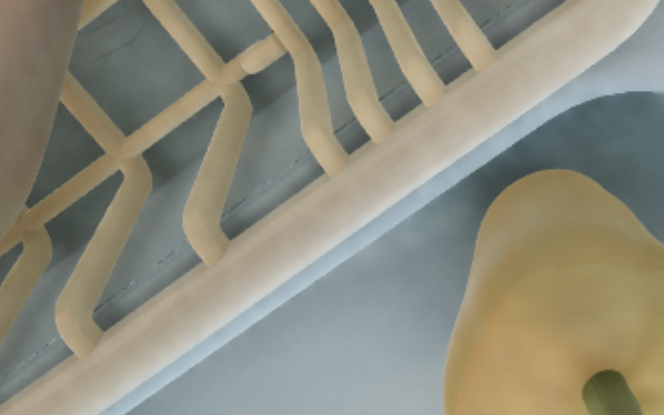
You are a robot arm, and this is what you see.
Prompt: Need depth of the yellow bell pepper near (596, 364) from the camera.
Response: Somewhere near 14.6 cm.

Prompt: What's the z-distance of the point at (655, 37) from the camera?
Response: Roughly 12.7 cm from the viewpoint.

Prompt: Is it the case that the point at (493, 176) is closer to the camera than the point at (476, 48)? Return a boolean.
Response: false

